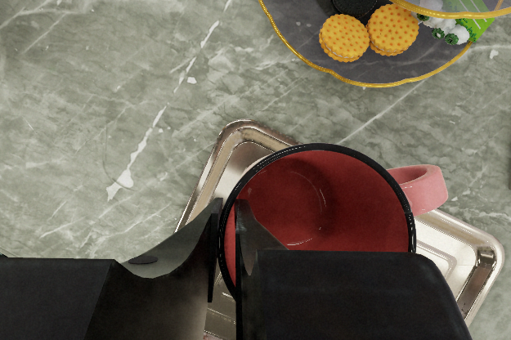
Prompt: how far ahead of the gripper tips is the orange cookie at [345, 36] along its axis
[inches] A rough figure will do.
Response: Roughly 8 inches.

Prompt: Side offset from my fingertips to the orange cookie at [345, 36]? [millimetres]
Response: Right: 98 millimetres.

